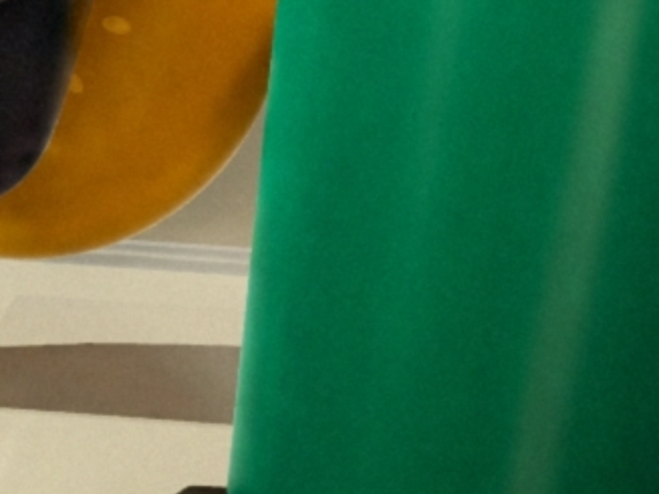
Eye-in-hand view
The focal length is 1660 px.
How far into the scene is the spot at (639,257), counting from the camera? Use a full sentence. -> In camera coordinates, the spot at (639,257) has a depth of 9.0 cm.
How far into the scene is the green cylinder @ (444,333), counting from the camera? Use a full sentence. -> In camera coordinates, the green cylinder @ (444,333) has a depth of 8.9 cm.
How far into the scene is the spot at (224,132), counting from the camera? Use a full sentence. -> In camera coordinates, the spot at (224,132) has a depth of 22.4 cm.
